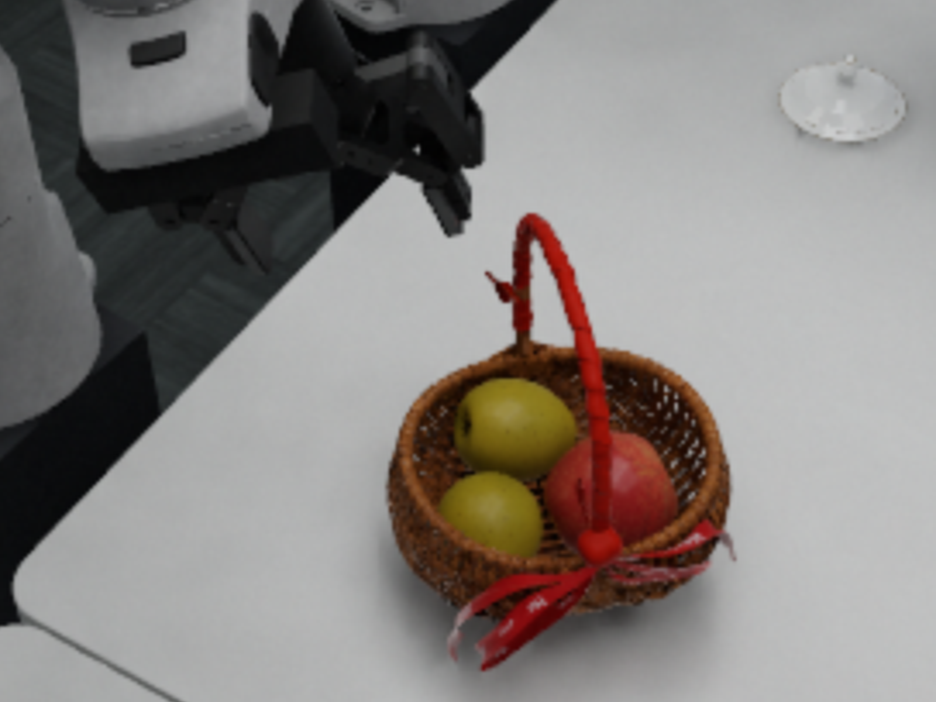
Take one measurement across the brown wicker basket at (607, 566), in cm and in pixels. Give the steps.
Physical size ~ 18.2 cm
Opposite edges: (399, 553), (661, 364)
Size in pixels = sqrt((661 - 399)**2 + (553 - 364)**2) = 323 px
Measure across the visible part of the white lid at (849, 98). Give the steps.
Physical size ~ 9.1 cm
Opposite edges: (777, 98), (905, 98)
Size in pixels = 905 - 777 = 128 px
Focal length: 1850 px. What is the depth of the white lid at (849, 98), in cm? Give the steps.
Distance from the camera = focal length * physical size / size in pixels = 1850 * 9.1 / 128 = 131.5 cm
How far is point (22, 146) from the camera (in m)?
1.057
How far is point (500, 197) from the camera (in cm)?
127.9
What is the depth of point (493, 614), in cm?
96.5
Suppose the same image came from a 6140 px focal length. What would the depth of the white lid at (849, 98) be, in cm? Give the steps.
Distance from the camera = focal length * physical size / size in pixels = 6140 * 9.1 / 128 = 436.5 cm
